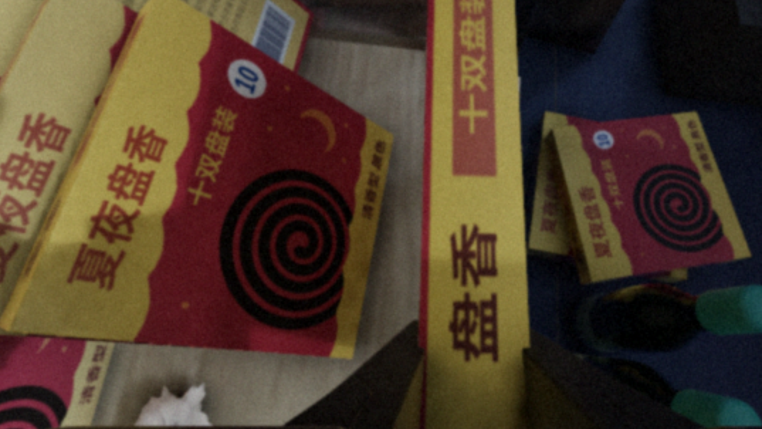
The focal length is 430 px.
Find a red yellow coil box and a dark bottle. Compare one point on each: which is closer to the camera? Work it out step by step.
Red yellow coil box: at (461, 267), depth ≈ 9.1 cm
Dark bottle: at (660, 318), depth ≈ 24.1 cm
Comparison: 9.1 < 24.1
Closer to the camera: red yellow coil box
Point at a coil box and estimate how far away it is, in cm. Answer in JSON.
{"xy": [542, 227], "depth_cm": 35.7}
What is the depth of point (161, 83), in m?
0.164
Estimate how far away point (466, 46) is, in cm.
10.7
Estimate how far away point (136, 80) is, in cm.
15.8
